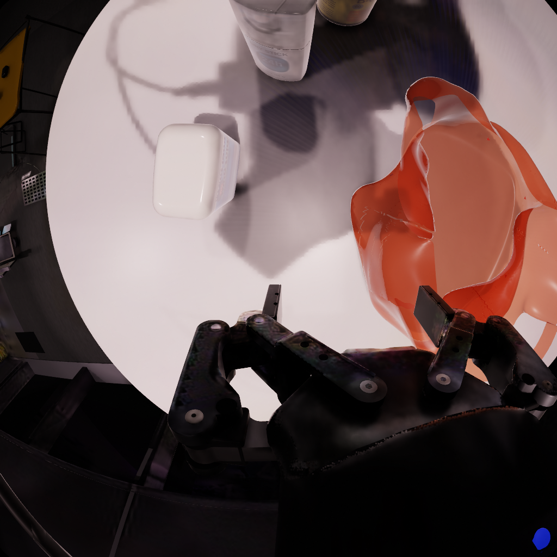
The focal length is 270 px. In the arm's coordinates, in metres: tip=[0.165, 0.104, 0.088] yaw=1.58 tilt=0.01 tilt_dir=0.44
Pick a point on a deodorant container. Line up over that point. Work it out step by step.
Deodorant container: pixel (276, 63)
Going straight down, the gripper lands at: (330, 248)
Error right in the picture ≈ -0.046 m
Error up in the picture ≈ 0.158 m
Picture right, in the arm's axes = (cos(yaw), sin(yaw)) = (cos(1.58), sin(1.58)) = (-0.009, 1.000)
Picture up, in the arm's axes = (-sin(yaw), cos(yaw)) = (-1.000, -0.009)
Move = error right × picture right + error up × picture up = -0.046 × (-0.009, 1.000) + 0.158 × (-1.000, -0.009) = (-0.158, -0.047) m
Target = tip + move = (0.165, 0.104) + (-0.158, -0.047) = (0.007, 0.057) m
Length of the move = √((-0.158)² + (-0.047)²) = 0.165 m
Lined up before the move (within 0.02 m)? 0.165 ≥ 0.02, so no
